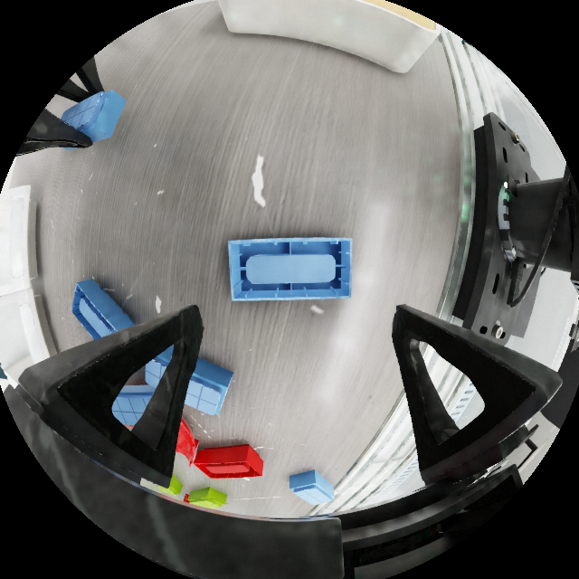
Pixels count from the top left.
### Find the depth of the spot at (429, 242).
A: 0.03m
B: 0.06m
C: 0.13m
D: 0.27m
C

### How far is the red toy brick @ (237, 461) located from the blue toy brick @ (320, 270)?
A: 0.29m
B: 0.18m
B

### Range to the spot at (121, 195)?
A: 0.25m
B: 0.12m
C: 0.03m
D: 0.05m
B

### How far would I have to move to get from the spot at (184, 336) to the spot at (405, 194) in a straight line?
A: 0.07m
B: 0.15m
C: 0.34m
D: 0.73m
B

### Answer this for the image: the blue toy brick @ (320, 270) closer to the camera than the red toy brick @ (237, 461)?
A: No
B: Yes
B

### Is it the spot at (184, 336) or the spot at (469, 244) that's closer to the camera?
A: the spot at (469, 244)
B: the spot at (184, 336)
B

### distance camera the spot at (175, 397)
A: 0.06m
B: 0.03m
A

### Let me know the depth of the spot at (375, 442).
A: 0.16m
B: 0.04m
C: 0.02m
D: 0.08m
A

